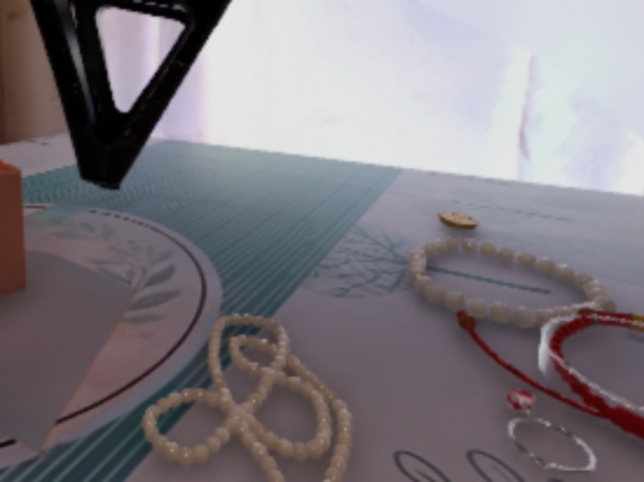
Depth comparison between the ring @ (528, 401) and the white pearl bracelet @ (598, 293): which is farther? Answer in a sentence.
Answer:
Between the white pearl bracelet @ (598, 293) and the ring @ (528, 401), the one that lies farther from the camera is the white pearl bracelet.
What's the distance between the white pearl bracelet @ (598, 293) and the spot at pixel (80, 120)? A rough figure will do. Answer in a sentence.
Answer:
The Euclidean distance from the white pearl bracelet @ (598, 293) to the spot at pixel (80, 120) measures 0.21 m.
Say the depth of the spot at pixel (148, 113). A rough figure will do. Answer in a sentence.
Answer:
The camera is separated from the spot at pixel (148, 113) by 0.14 m.
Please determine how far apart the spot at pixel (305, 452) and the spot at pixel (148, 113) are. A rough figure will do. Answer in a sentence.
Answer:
The distance separating the spot at pixel (305, 452) and the spot at pixel (148, 113) is roughly 0.10 m.
